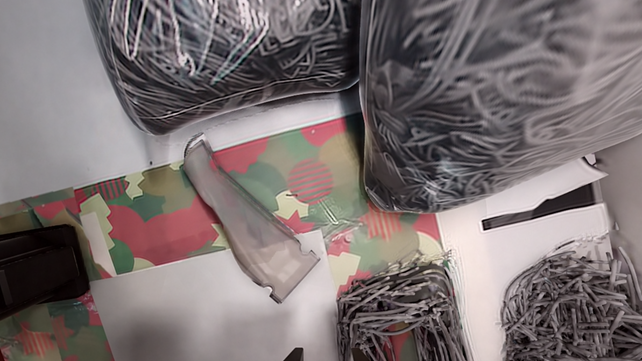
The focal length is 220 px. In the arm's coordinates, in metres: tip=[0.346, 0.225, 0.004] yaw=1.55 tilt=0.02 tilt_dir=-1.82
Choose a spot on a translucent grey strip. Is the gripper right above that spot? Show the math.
Translucent grey strip: pixel (259, 250)
Spot straight below the gripper: (329, 267)
Offset right in the image ≈ -0.059 m
Offset up in the image ≈ 0.017 m
Image right, in the arm's axes = (cos(yaw), sin(yaw)) = (cos(1.55), sin(1.55)) = (0.021, 1.000)
Image up, in the arm's axes = (-sin(yaw), cos(yaw)) = (-1.000, 0.021)
Move = offset right · image right + offset up · image up = -0.059 · (0.021, 1.000) + 0.017 · (-1.000, 0.021) = (-0.018, -0.059) m
New position = tip + move = (0.346, 0.225) + (-0.018, -0.059) = (0.328, 0.166) m
Length of the move = √((-0.018)² + (-0.059)²) = 0.062 m
Lined up (within 0.02 m)? 0.062 ≥ 0.02, so no
